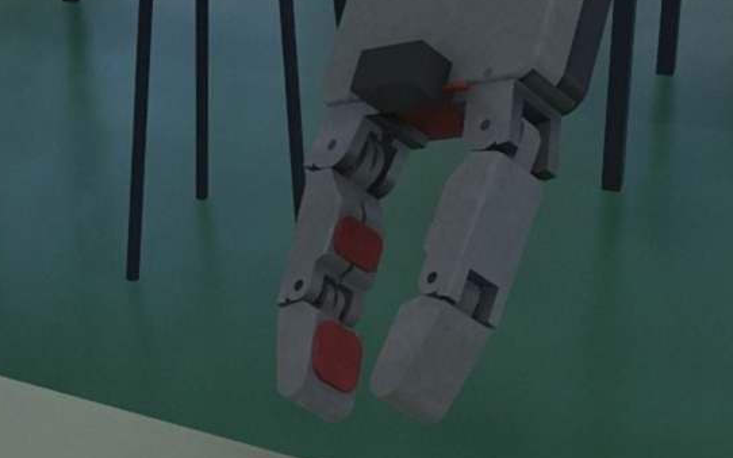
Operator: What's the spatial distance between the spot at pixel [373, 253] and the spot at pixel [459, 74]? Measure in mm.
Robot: About 99 millimeters
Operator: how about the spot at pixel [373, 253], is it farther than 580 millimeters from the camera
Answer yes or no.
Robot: Yes
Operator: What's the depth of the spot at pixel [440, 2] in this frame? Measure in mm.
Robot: About 961 millimeters
